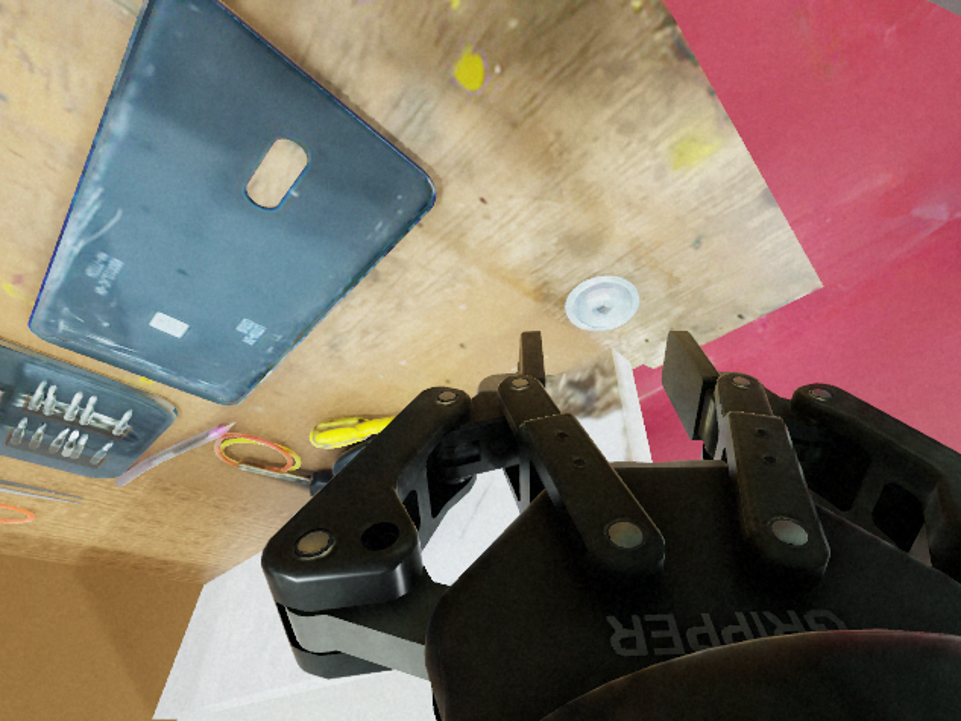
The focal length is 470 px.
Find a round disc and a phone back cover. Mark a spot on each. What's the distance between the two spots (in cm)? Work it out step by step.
Round disc: at (592, 301), depth ≈ 19.0 cm
Phone back cover: at (228, 301), depth ≈ 18.3 cm
Gap in the image plane ≈ 14.4 cm
Depth gap = 19.0 − 18.3 = 0.7 cm
Distance = √(gap in the image plane² + depth gap²) = √(14.4² + 0.7²) = 14.4 cm
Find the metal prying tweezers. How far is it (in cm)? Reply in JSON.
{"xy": [6, 483], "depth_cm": 28.5}
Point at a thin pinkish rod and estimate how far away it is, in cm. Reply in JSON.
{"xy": [182, 448], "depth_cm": 25.6}
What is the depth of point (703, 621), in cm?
6.5
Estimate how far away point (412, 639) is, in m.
0.07
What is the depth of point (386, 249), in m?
0.16
